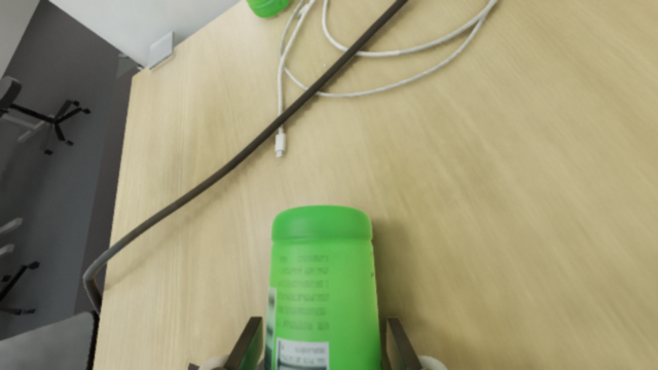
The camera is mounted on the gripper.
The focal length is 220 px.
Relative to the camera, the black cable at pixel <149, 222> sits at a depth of 218 mm.
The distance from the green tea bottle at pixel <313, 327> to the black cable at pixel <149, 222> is 210 mm.
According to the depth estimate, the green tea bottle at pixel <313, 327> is 101 mm from the camera.
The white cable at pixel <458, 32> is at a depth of 189 mm.
